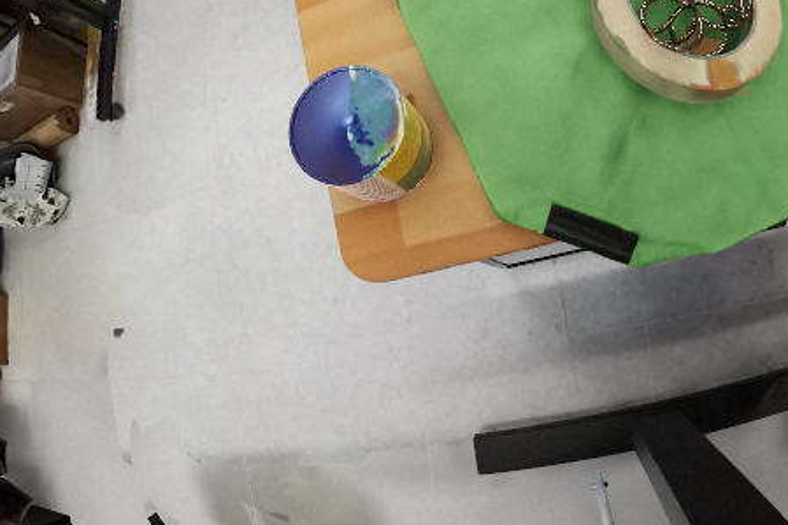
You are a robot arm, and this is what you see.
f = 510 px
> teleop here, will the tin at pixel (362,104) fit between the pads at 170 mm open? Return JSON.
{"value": true}
